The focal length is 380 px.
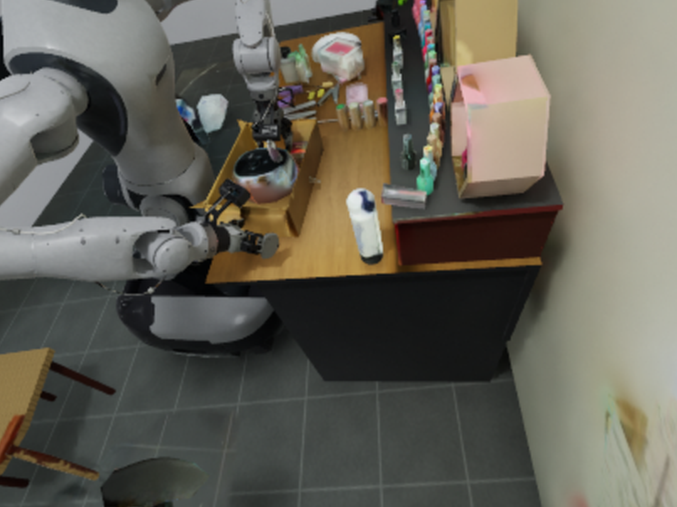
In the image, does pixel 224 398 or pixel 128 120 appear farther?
pixel 224 398

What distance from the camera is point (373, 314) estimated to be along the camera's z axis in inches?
41.04

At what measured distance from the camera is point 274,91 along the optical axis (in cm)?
94.1

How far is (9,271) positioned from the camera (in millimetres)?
559

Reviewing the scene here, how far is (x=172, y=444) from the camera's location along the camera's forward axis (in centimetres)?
153.5

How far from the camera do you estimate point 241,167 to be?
39.87 inches

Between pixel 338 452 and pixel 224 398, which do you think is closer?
pixel 338 452

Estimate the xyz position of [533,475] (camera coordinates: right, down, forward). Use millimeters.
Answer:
(633, 723, 1265)

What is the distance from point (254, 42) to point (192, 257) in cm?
51.3

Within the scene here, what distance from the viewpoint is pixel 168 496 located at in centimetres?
72.9

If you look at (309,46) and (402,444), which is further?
(309,46)

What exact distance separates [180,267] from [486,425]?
120.8cm

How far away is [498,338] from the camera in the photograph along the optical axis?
1124 mm

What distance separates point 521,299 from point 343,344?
55.7 centimetres

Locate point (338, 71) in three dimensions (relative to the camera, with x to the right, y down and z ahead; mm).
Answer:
(-1, -630, 1304)

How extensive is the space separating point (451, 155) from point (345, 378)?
3.404 ft

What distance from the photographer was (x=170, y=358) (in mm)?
1763
